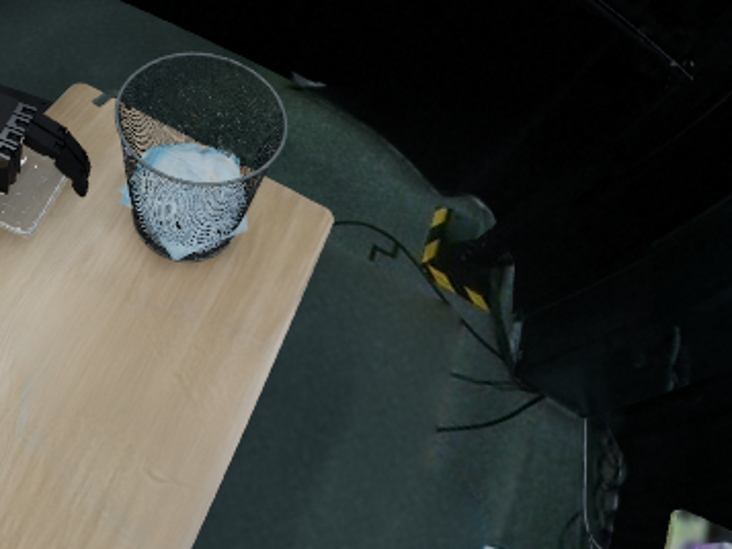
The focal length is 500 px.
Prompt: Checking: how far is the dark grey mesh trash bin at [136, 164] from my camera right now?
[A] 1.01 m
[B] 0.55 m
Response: B

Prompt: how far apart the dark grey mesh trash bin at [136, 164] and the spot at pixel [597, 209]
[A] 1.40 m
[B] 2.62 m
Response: A

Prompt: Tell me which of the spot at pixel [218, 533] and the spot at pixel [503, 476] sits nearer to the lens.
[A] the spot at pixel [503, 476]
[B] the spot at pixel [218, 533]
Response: B

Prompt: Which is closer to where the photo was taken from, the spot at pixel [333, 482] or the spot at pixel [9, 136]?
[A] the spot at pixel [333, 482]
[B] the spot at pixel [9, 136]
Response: B

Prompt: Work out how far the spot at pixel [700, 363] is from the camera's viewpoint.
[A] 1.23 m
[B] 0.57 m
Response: A

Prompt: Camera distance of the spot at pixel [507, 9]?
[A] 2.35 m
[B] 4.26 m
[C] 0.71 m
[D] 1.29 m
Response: D

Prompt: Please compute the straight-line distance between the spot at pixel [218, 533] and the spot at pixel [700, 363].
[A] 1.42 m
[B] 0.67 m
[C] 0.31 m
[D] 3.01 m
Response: A

